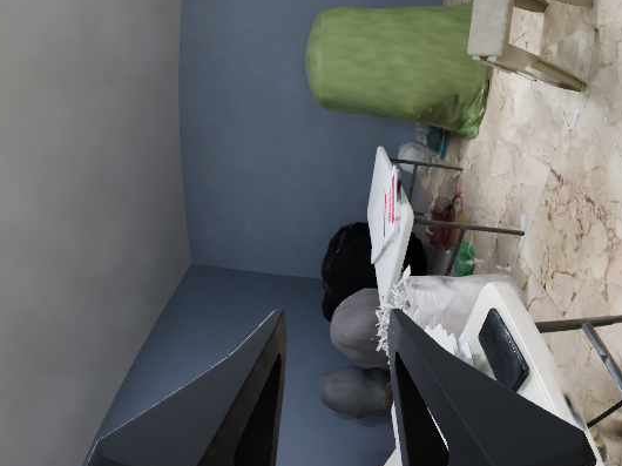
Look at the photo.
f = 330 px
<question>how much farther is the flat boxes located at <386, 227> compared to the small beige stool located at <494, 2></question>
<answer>66.2 centimetres</answer>
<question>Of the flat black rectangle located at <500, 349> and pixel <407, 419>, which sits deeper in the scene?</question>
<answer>the flat black rectangle located at <500, 349></answer>
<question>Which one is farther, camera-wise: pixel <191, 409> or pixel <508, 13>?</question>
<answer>pixel <508, 13></answer>
